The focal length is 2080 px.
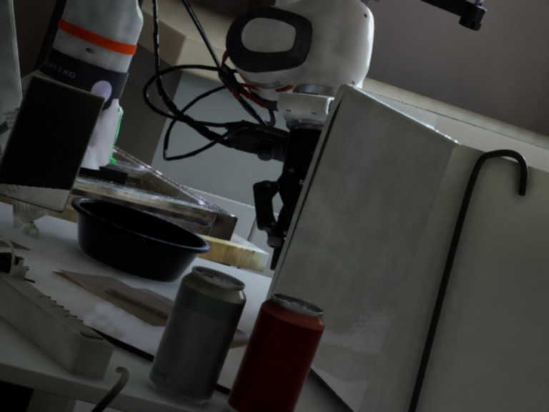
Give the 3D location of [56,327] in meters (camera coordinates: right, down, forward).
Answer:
(-0.209, 0.116, 1.996)

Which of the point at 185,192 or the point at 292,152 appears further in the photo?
the point at 185,192

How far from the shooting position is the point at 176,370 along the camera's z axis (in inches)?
78.63

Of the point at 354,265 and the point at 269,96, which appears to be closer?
the point at 354,265

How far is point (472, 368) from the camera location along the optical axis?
214.6 centimetres

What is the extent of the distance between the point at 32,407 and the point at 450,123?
6.763 feet

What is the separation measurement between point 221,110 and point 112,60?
1104 millimetres

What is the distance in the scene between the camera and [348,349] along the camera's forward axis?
2.189 metres

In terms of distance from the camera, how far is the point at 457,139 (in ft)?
7.009

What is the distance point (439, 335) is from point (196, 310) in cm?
28.1

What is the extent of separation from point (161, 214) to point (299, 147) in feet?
1.626

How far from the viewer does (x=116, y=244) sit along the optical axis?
2517 millimetres

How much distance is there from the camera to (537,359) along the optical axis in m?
2.164

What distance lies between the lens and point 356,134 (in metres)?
2.341

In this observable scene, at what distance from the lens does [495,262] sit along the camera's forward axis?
2.126 metres

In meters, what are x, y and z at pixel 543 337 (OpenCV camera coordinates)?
(0.279, 0.136, 2.161)

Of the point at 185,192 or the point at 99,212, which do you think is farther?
the point at 185,192
